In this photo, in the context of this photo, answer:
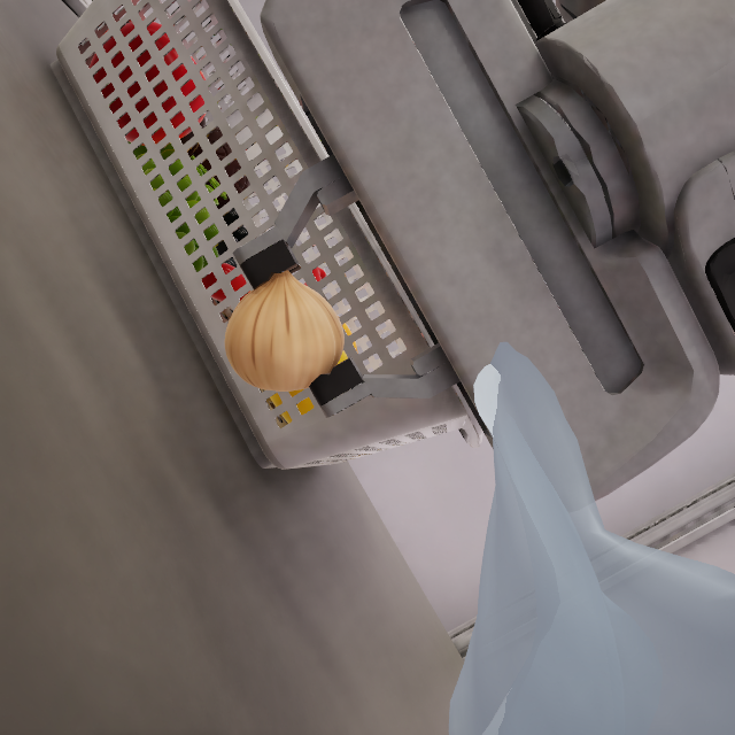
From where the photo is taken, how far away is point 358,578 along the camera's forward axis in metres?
0.438

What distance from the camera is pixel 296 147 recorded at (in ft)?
1.113

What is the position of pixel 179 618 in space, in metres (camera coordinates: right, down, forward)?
(-0.054, 0.072, 0.196)

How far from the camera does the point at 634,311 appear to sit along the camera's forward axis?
0.221 metres

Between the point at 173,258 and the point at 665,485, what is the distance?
584 millimetres

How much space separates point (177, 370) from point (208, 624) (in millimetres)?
137

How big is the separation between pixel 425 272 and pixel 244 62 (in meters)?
0.195

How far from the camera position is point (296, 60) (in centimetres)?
22.1

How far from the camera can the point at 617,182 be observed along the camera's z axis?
210 millimetres

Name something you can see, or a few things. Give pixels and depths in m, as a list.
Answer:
- white plastic basket [364, 426]: 0.333 m
- fake onion [284, 309]: 0.226 m

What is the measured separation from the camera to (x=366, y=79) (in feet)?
0.722

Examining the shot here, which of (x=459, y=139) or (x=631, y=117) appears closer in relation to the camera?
(x=631, y=117)

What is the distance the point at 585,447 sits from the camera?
225 mm

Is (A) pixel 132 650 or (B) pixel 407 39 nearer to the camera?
(A) pixel 132 650

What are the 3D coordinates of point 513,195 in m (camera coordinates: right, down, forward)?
(0.048, -0.056, 0.224)

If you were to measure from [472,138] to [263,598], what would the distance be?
7.28 inches

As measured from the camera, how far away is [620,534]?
73.1 cm

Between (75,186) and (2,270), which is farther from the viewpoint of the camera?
(75,186)
